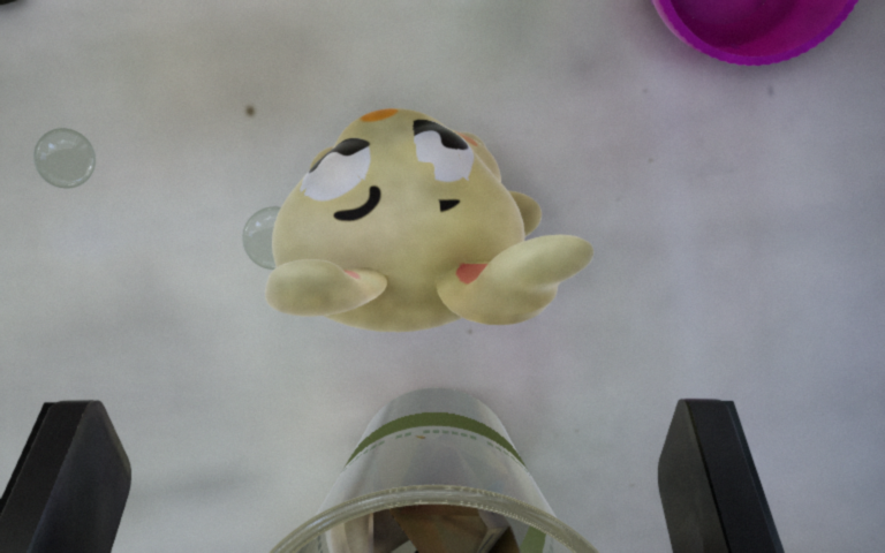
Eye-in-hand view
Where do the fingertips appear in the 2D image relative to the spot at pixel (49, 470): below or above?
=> Above.
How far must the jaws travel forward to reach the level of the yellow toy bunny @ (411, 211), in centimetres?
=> 4.6
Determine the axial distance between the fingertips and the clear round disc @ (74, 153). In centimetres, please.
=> 12.8
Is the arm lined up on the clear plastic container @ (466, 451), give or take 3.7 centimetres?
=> Nope.
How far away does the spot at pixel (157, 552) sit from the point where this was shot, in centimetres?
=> 30.4
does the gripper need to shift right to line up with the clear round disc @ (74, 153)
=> Nope.
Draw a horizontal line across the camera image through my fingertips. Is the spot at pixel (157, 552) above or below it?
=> Below.
